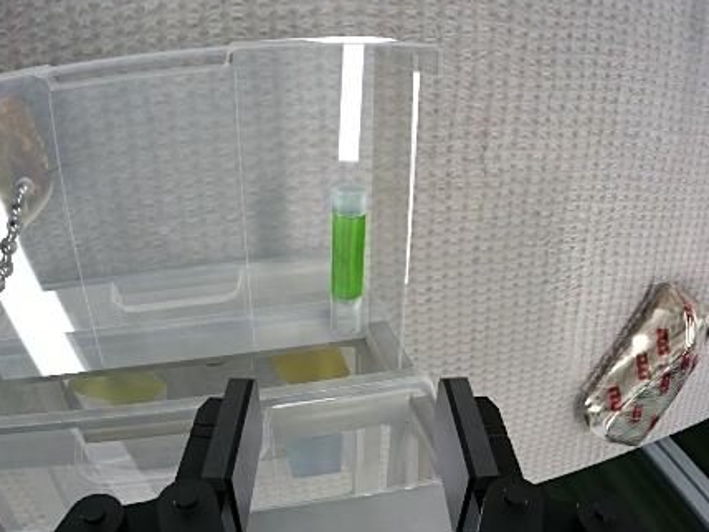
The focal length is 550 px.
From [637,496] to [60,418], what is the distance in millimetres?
664

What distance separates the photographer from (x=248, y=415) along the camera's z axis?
124 millimetres

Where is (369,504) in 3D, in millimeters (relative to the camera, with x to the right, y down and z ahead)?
(5, 73, 158)

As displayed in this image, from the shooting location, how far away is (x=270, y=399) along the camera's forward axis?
0.203m

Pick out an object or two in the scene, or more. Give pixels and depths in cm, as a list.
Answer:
- silver snack pack (640, 379): 41.6 cm
- steel beads (15, 228): 19.8 cm
- green cylinder (352, 276): 24.2 cm

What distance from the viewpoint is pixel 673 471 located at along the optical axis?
579mm

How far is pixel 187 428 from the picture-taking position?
0.652 feet

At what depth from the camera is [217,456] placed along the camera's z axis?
0.109 meters

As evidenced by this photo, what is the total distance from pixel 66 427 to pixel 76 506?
0.356 ft

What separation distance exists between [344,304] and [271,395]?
6.0cm

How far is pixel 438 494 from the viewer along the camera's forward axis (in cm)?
16.3

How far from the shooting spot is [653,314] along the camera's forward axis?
0.413m

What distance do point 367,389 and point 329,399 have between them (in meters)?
0.016

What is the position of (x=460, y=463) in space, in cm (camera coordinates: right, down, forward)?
(2.3, 4.3, 11.3)

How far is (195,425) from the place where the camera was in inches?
4.86
